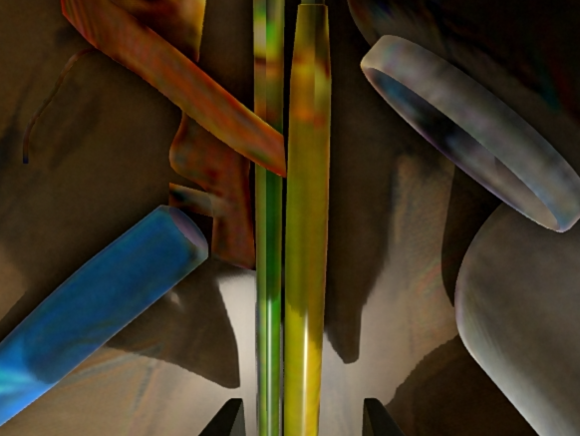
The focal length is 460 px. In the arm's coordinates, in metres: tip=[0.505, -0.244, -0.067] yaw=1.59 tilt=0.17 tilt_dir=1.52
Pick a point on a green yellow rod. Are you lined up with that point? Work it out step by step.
Green yellow rod: pixel (271, 331)
Going straight down, the gripper lands at: (301, 408)
Gap right in the image ~ -0.006 m
Gap up in the image ~ 0.020 m
Image right, in the arm's axes = (cos(yaw), sin(yaw)) = (cos(1.59), sin(1.59)) = (-0.019, 1.000)
Image up, in the arm's axes = (-sin(yaw), cos(yaw)) = (-1.000, -0.019)
Move = gap right * image right + gap up * image up = -0.006 * (-0.019, 1.000) + 0.020 * (-1.000, -0.019) = (-0.020, -0.006) m
Target = tip + move = (0.505, -0.244) + (-0.020, -0.006) = (0.485, -0.250) m
Distance to move = sqrt((-0.020)**2 + (-0.006)**2) = 0.021 m
Lined up (within 0.02 m)? 0.021 >= 0.02, so no
